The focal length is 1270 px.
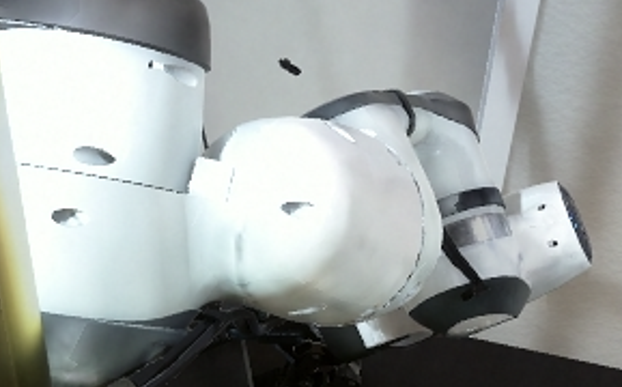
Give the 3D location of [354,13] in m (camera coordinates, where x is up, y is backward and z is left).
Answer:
(0.257, -1.813, -0.062)

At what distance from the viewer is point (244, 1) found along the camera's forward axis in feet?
6.07

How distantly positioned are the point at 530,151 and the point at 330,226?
3.730 ft

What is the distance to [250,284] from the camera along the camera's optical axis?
0.61 metres

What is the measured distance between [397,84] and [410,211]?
48.28 inches

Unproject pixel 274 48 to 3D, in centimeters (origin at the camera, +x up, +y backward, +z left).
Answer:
(21.6, -189.3, 5.4)

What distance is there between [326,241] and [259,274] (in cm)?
3.5

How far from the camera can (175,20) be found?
0.59m

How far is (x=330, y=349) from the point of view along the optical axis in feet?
3.46

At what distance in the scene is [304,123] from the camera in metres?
0.63

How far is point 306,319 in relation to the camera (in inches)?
25.86

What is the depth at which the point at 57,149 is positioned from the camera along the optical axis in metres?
0.57

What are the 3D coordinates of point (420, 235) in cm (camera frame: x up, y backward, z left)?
(-2.2, -68.0, -5.9)

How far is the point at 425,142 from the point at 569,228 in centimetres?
13.8

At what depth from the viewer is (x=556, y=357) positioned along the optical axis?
47.67 inches

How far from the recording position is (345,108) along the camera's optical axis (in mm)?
763
